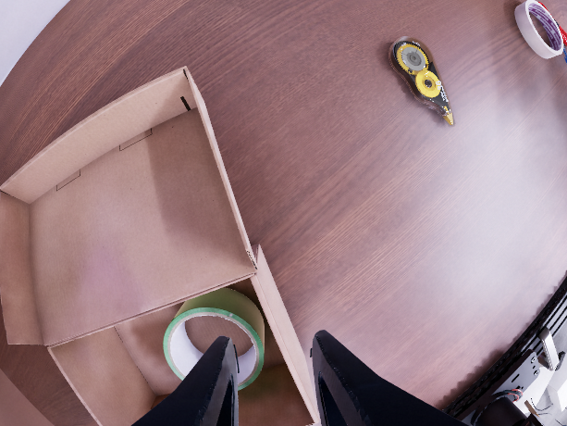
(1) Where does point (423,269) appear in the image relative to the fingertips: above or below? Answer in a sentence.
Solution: Point (423,269) appears above the fingertips in the image.
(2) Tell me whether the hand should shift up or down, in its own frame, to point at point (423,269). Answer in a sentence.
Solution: To aim directly at point (423,269), the end effector must shift, in its own frame, down.
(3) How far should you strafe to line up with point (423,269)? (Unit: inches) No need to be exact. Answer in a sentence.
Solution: The side-to-side move that centers the gripper on point (423,269) is 7 inches right.
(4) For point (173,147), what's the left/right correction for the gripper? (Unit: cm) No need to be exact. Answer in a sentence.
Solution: Relative to the jaws, the side-to-side position of point (173,147) is 6 centimetres left.
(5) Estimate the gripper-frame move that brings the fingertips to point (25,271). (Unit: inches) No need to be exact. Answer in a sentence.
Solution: The fingertips will meet point (25,271) after a gripper-frame move of 8 inches left, 1 inch down and 4 inches forward.
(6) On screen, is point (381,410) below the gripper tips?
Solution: Yes.
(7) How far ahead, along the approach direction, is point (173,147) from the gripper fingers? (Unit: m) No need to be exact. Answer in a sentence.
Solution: To be level with point (173,147), the gripper must still advance 0.14 metres.
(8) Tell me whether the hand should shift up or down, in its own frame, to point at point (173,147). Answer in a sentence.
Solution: For pointing at point (173,147), the required vertical shift in the gripper frame is up.
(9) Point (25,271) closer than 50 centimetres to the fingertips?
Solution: yes
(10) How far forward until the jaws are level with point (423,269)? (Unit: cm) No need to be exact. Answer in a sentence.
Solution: The axial distance from the jaws to point (423,269) is 16 centimetres.
